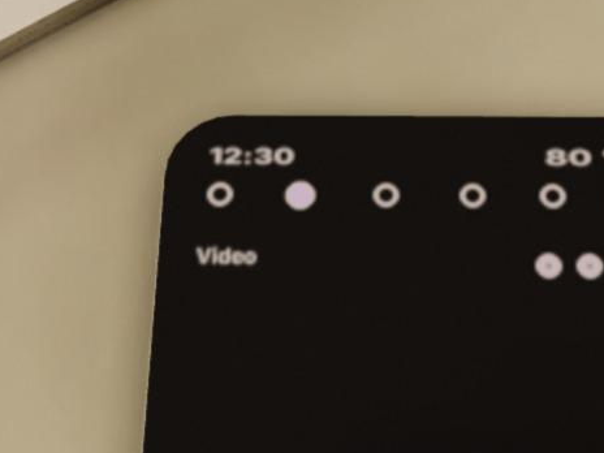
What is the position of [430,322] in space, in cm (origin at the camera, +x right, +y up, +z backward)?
(1.8, -1.4, -13.9)

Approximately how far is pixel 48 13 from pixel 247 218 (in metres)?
0.05

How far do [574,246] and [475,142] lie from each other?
22 millimetres

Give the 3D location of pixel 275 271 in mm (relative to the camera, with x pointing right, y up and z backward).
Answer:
(-4, -7, -144)

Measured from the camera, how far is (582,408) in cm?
13.3

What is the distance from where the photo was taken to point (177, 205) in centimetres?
14.9

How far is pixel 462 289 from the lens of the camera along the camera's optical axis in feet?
0.46

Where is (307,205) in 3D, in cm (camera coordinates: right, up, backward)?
(0.1, 0.3, -14.7)

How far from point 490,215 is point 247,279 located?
0.04 m

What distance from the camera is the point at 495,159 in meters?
0.15

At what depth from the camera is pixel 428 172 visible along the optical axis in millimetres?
147

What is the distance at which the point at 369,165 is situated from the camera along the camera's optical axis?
148 millimetres

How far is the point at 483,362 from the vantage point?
136 millimetres

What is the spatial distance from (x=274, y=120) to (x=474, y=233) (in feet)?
0.12

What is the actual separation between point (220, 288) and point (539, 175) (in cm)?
5.1

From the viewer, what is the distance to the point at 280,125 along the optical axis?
15.2cm

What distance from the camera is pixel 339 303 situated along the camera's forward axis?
14.1 centimetres

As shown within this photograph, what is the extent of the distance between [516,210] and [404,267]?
19mm
